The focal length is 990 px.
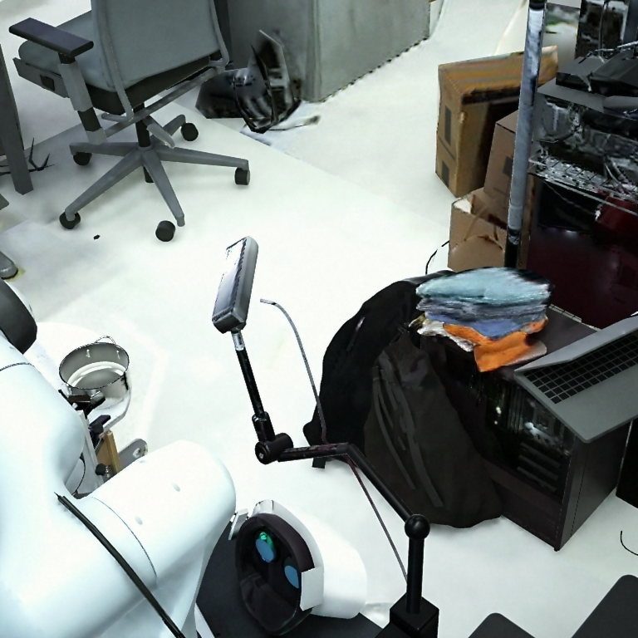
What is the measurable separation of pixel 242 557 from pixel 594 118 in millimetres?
1246

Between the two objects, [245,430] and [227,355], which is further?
[227,355]

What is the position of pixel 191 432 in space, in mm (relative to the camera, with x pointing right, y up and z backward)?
(-328, -292, -2558)

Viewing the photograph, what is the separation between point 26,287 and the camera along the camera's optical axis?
305.0cm

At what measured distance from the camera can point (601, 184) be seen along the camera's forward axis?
7.123 ft

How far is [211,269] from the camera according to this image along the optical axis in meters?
3.086

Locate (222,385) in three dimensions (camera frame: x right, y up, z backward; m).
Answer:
(-0.261, -0.181, -2.686)

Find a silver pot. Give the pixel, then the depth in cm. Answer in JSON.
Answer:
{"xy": [100, 372], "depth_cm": 190.4}

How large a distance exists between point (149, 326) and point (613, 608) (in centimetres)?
155.6

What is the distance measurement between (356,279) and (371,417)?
88.3cm

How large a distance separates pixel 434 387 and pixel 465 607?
0.475 meters

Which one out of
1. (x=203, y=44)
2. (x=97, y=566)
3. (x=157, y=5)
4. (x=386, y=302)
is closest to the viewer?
(x=97, y=566)

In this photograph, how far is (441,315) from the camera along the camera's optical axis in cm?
207.9

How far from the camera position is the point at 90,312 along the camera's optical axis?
2946mm

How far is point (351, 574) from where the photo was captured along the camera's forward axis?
123.3cm

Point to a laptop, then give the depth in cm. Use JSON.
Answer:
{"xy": [591, 402], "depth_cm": 196.0}

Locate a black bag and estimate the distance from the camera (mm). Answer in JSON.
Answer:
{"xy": [414, 425], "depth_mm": 2126}

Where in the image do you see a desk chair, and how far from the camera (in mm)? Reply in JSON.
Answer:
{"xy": [125, 64], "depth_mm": 2919}

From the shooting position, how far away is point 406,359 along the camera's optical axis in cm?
213.0

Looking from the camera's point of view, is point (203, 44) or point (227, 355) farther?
point (203, 44)

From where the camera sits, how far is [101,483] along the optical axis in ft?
5.141
